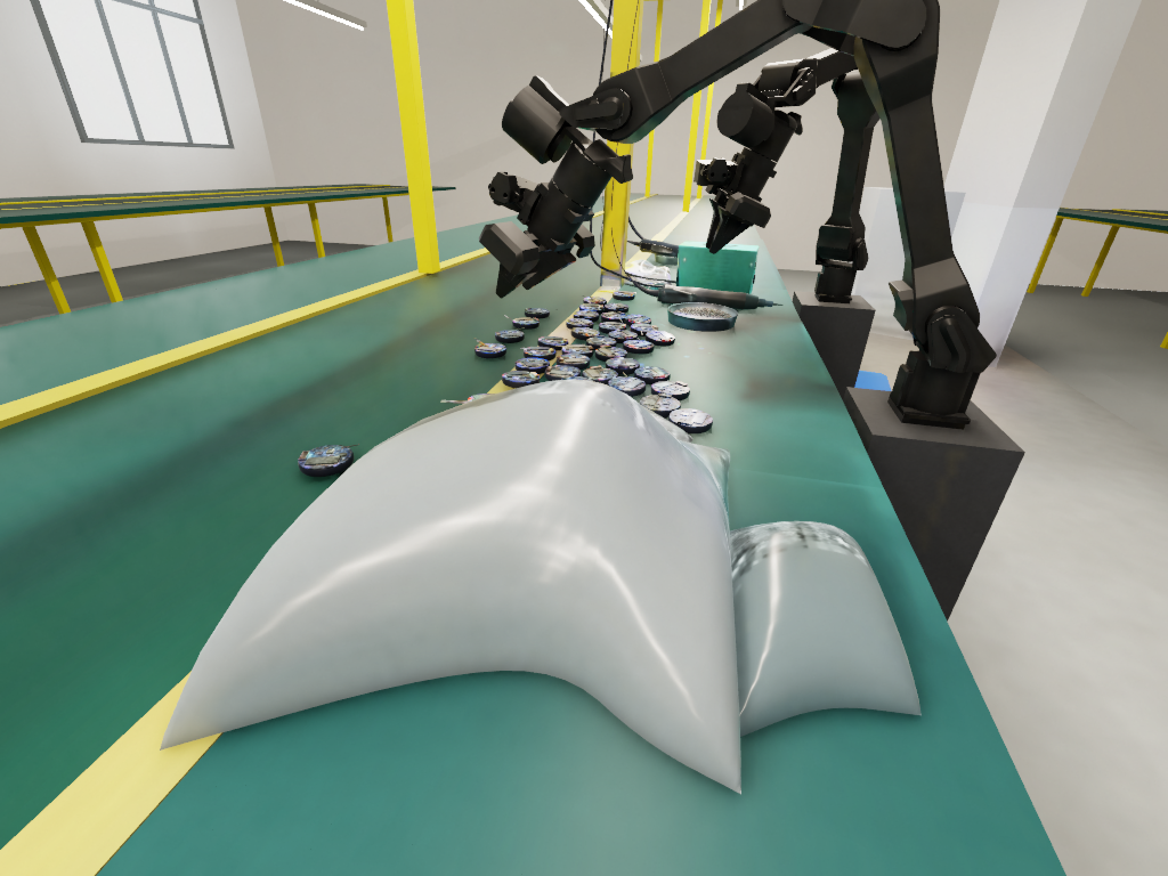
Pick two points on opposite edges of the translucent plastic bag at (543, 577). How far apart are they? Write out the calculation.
Real size: about 23.9 cm
Opposite edges: (263, 556), (733, 592)
Size in the image = sqrt((733 - 263)^2 + (592 - 556)^2) = 471 px
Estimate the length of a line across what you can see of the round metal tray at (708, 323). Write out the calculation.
Real size: about 11.5 cm
Opposite edges: (667, 313), (735, 320)
Size in the image = sqrt((735 - 667)^2 + (320 - 313)^2) = 68 px
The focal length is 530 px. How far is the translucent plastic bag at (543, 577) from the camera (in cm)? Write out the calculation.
Distance from the camera = focal length * real size / size in the image = 530 * 23.9 / 471 = 26.9 cm
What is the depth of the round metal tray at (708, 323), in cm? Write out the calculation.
Distance from the camera = focal length * real size / size in the image = 530 * 11.5 / 68 = 89.6 cm
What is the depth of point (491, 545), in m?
0.272
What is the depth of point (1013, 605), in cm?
134.5
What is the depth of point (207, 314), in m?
0.912
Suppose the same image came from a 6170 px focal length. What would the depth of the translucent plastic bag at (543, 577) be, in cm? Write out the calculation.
Distance from the camera = focal length * real size / size in the image = 6170 * 23.9 / 471 = 313.1 cm
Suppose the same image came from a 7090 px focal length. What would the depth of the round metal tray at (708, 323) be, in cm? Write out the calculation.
Distance from the camera = focal length * real size / size in the image = 7090 * 11.5 / 68 = 1199.0 cm
